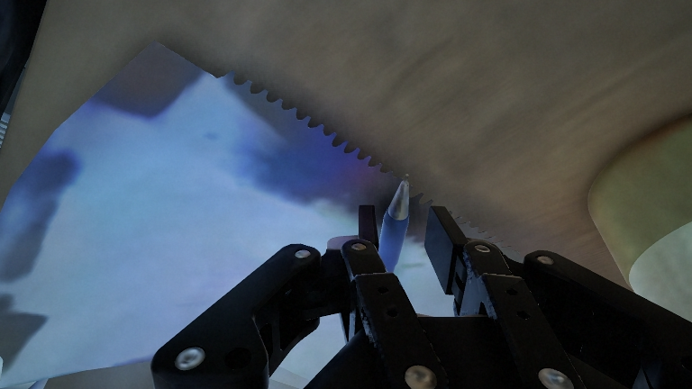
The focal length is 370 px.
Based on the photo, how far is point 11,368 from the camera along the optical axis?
0.190 m

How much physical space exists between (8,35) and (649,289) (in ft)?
0.902

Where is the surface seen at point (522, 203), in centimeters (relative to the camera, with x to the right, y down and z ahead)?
(9.8, 0.5, 20.7)

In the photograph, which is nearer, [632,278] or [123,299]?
[632,278]

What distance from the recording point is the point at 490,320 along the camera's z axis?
0.301 feet

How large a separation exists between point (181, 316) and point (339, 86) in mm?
180

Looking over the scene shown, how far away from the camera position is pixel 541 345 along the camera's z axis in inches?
3.08

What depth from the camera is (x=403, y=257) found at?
21.4 cm

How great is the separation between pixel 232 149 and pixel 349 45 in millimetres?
61

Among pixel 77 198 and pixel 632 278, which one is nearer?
pixel 77 198

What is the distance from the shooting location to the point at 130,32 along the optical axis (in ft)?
0.434

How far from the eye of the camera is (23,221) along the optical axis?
147 millimetres

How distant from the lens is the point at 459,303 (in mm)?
129

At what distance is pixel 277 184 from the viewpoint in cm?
16.6

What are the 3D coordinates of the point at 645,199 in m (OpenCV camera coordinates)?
(0.129, 0.002, 0.161)

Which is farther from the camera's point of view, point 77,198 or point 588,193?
point 588,193

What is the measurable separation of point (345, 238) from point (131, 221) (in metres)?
0.097
